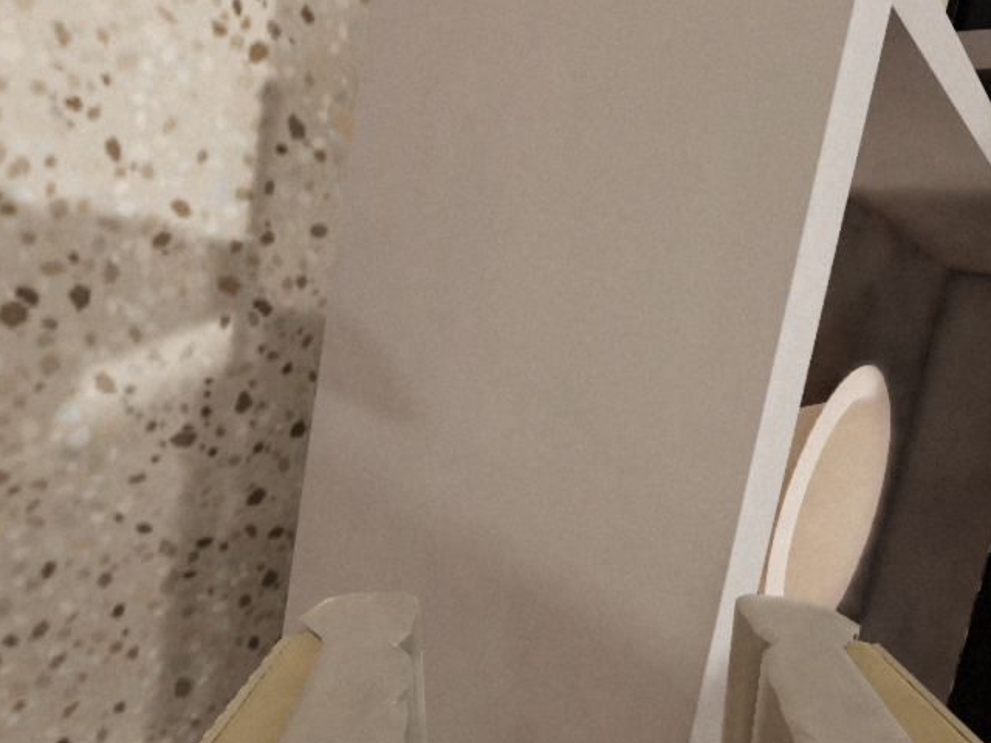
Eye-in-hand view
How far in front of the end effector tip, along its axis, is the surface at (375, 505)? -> ~3.5 inches
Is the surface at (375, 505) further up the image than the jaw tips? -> yes
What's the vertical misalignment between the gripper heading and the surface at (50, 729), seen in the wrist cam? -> 5.2 inches down
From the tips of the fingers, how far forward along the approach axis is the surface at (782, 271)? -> ~1.5 inches
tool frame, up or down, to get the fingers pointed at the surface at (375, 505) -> down
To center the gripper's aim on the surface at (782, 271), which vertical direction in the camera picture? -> up
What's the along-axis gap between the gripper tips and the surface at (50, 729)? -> ~4.7 inches
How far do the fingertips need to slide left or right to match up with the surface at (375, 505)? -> 2.0 inches left
